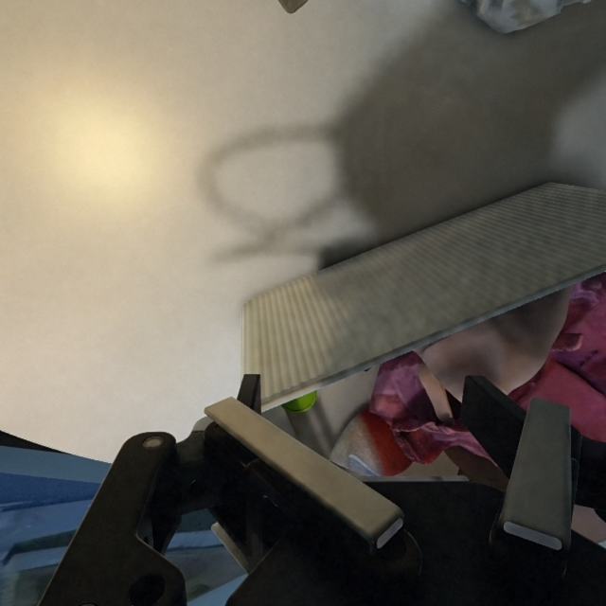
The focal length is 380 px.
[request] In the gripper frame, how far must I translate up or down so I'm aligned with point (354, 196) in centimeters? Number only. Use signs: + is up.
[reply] 8.9
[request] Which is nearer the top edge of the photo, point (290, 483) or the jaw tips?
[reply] the jaw tips
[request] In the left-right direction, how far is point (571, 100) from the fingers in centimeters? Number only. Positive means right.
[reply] 23.5
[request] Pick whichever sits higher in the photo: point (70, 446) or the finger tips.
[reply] the finger tips
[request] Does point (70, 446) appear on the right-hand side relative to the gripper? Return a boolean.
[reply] false
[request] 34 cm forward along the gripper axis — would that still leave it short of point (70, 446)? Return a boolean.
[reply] false
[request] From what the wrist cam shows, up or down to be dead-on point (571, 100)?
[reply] up
